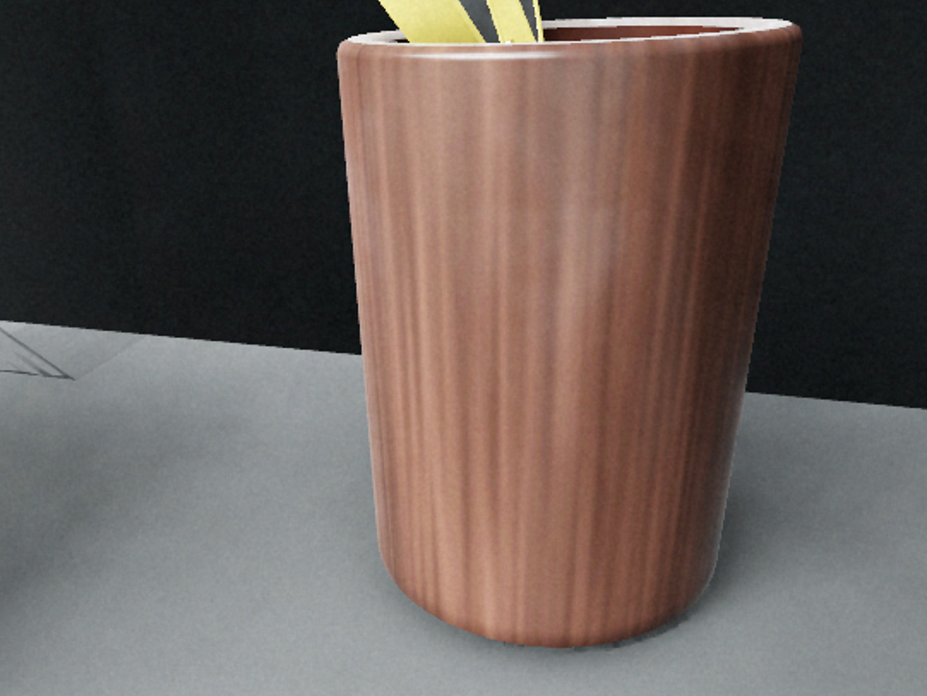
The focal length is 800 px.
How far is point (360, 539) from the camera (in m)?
0.193
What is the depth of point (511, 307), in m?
0.124
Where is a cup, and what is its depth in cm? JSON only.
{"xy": [540, 203], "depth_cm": 11.6}
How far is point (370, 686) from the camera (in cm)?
15.2
